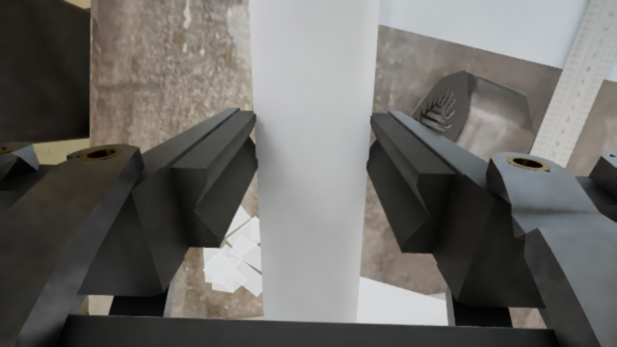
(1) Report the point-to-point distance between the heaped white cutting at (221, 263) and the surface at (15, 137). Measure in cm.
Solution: 20.1 centimeters
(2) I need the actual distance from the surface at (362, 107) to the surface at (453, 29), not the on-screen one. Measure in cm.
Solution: 17.6 centimeters
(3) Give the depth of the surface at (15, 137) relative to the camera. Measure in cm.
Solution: 21.1 centimeters
